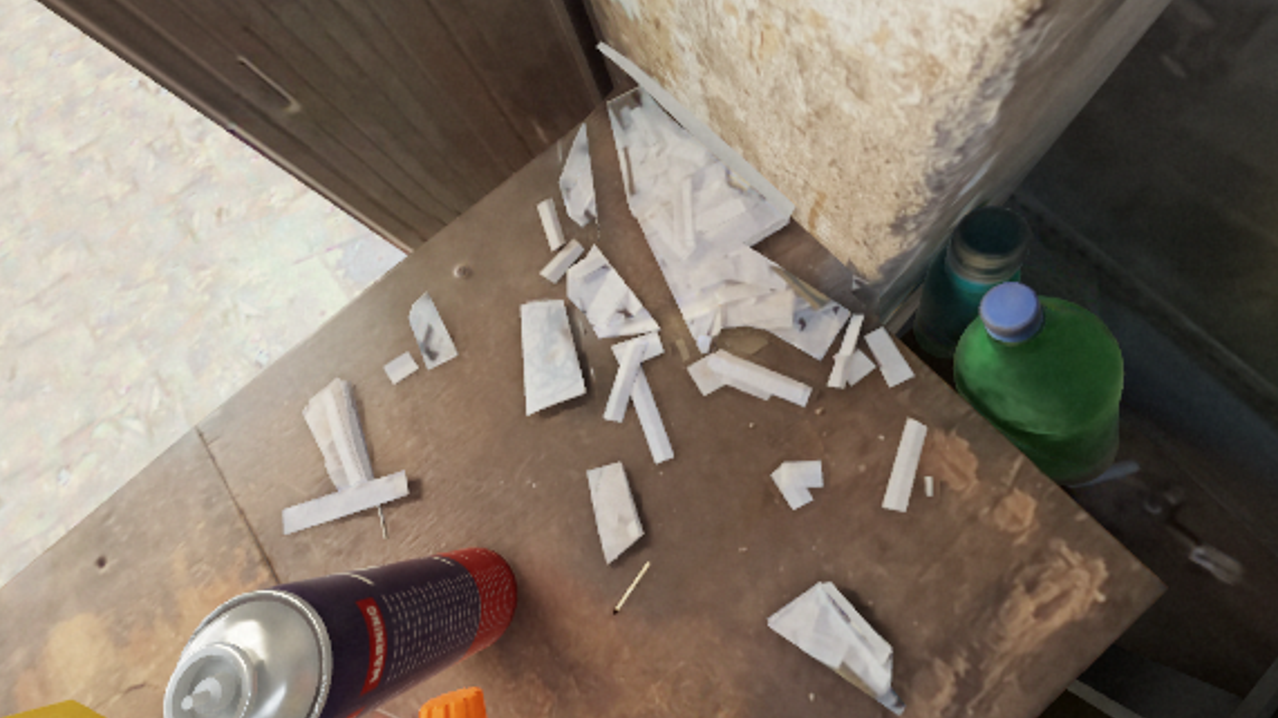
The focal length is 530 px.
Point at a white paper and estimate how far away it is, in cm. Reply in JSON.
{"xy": [556, 367], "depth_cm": 37.7}
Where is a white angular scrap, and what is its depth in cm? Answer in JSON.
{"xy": [853, 647], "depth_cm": 31.5}
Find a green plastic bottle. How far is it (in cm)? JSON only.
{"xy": [1057, 376], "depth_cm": 30.9}
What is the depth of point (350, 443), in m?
0.38
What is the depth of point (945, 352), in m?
0.55
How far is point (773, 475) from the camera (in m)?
0.35
